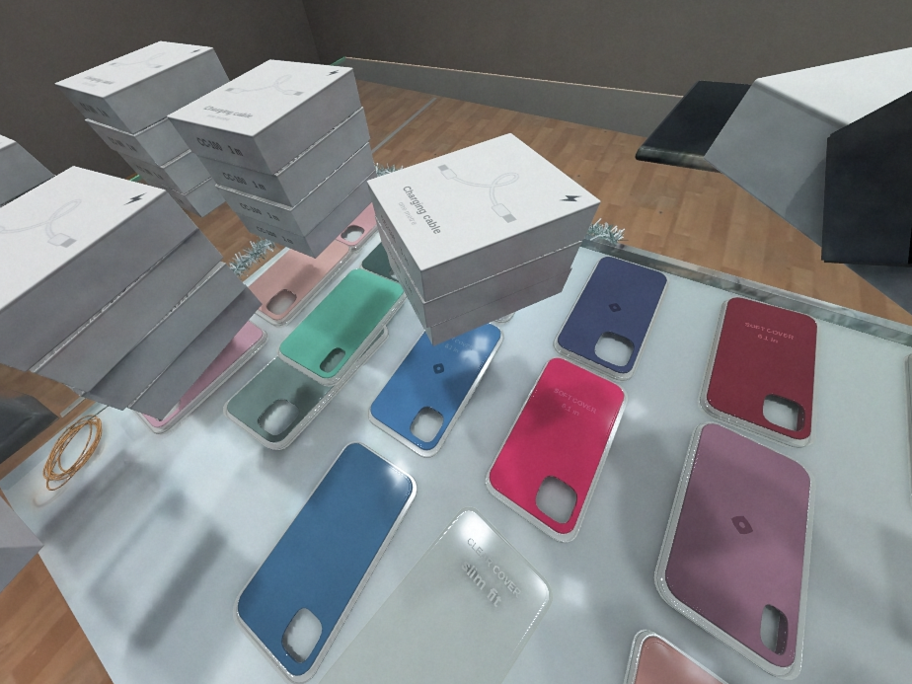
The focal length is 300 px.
the white cable box at (469,201) broader than 20 centimeters
Answer yes or no. -> no
I want to know how far the white cable box at (469,201) is from the camera. Use a full sentence. -> Looking through the camera, the white cable box at (469,201) is about 12.9 centimeters away.
